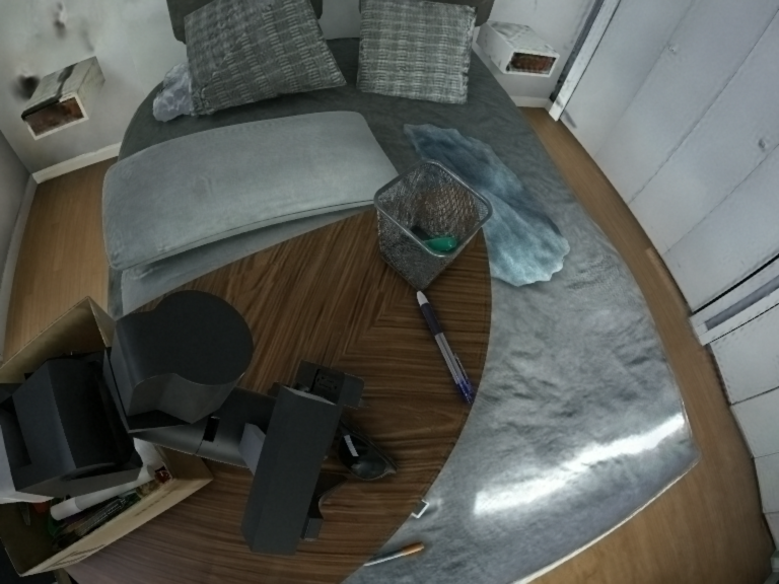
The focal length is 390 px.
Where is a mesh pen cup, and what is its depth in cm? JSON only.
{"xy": [418, 234], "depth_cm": 48.9}
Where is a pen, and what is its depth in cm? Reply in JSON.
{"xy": [438, 336], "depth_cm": 42.4}
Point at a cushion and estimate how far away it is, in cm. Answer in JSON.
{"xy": [229, 57], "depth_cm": 99.0}
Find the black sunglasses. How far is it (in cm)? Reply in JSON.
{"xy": [370, 462], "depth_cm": 35.2}
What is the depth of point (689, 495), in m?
1.253
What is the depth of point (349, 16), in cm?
145.5
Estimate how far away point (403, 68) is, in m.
1.265
